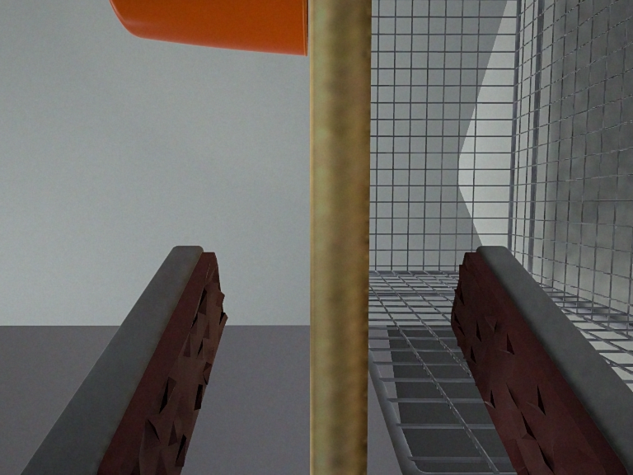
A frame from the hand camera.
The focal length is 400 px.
How much farther off is the surface at (593, 14) than the surface at (179, 331), in mm? -> 177
What is the direct line distance between the surface at (175, 25) and the surface at (338, 65), in mm? -> 149
Camera-wise, the surface at (320, 218) or the surface at (515, 93), which is closer? -> surface at (320, 218)
